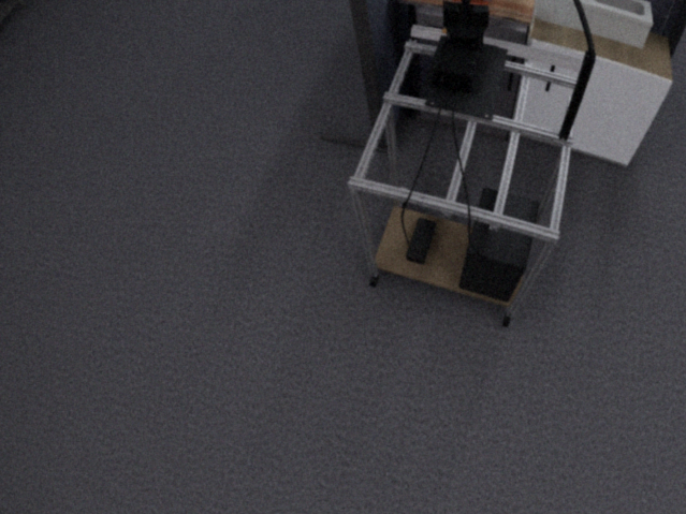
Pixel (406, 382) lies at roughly 4.8 feet from the camera.
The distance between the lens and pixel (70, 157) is 6.8 feet.
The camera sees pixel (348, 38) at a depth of 6.8 feet.
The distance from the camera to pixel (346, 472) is 4.5 feet.
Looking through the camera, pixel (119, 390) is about 5.1 feet away.
